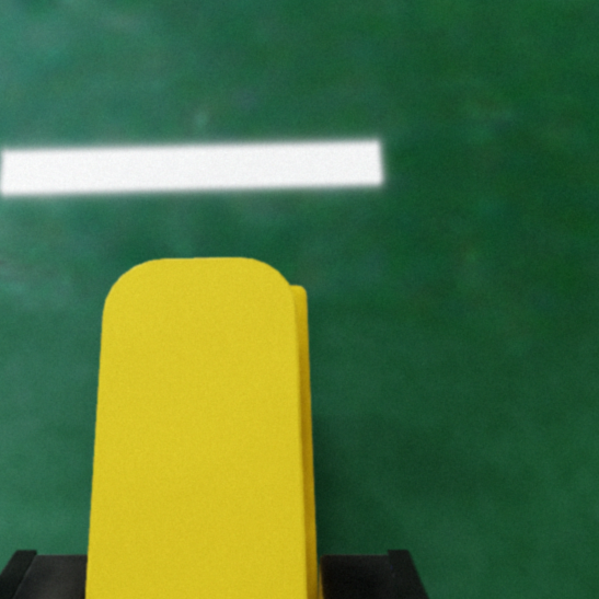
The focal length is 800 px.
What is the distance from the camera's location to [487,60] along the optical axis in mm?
212

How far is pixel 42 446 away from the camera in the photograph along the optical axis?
0.557 feet

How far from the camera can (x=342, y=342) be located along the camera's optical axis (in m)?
0.181

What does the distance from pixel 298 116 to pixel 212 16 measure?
0.127ft

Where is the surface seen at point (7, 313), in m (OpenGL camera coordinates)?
(-0.067, -0.003, -0.181)

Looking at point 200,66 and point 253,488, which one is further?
point 200,66

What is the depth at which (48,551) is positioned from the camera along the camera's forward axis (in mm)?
162

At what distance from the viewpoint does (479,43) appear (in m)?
0.214

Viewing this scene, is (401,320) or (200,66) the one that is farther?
(200,66)

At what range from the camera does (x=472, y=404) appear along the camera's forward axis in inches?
6.94

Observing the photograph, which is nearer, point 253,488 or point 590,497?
point 253,488

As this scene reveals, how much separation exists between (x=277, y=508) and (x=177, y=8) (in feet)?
0.520

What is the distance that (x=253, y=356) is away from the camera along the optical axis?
10.7cm

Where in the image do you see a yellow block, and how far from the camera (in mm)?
[174, 410], 104 mm

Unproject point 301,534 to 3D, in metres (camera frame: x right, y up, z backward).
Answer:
(0.000, -0.029, -0.099)

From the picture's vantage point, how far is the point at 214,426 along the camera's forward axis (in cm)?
10.4

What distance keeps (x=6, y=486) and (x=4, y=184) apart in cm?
7.3

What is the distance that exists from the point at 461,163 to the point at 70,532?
12.5cm
